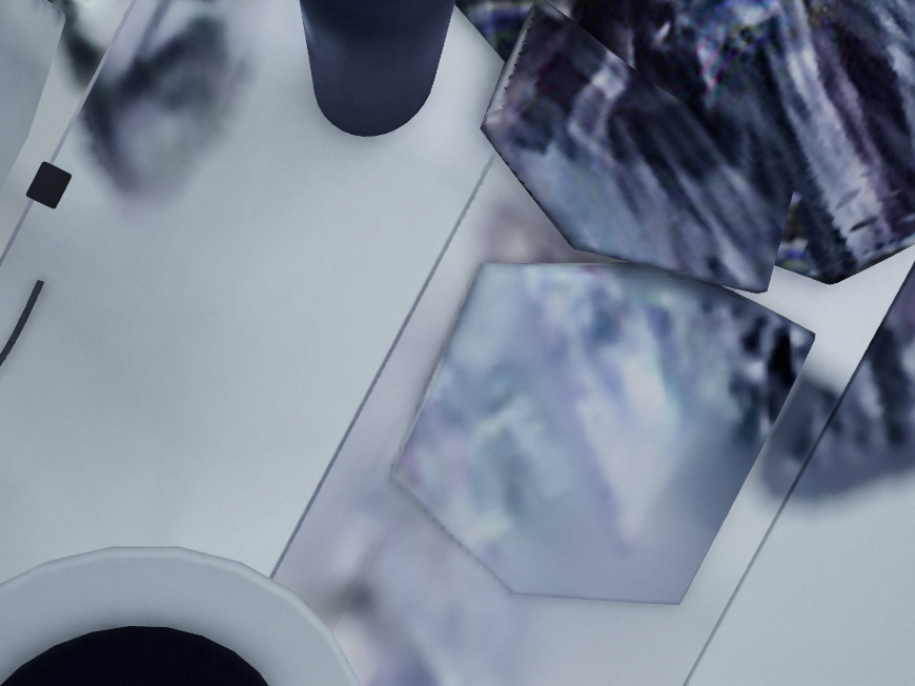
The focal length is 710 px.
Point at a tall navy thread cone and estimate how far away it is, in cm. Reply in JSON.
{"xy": [389, 5], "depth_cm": 25.0}
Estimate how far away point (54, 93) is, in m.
0.423
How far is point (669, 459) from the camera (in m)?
0.499
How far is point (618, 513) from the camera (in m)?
0.503
